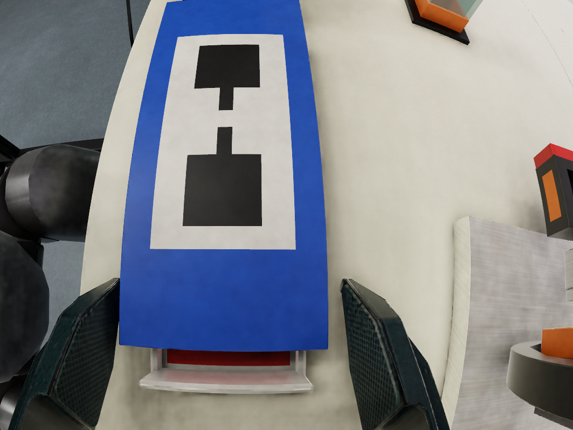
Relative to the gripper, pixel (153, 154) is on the left.
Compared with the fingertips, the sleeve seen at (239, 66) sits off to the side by 3 millimetres to the right.
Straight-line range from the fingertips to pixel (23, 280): 207 millimetres.
